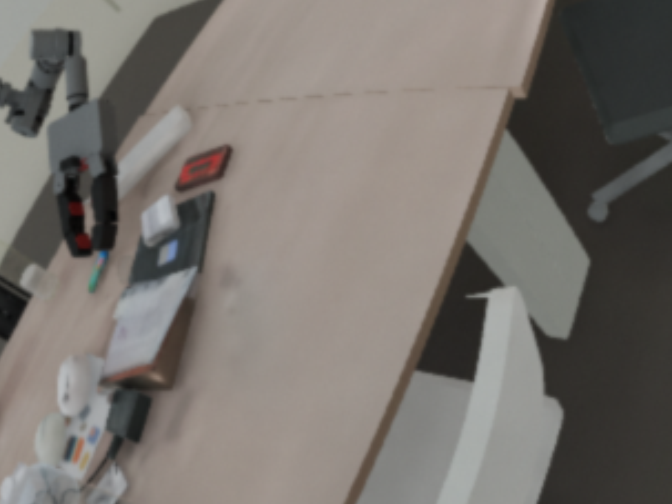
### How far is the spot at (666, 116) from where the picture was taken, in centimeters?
100 centimeters

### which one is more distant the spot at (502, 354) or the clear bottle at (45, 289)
the clear bottle at (45, 289)

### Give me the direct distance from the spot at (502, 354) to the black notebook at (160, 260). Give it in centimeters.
71 centimeters

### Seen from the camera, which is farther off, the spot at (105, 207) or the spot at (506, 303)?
the spot at (105, 207)

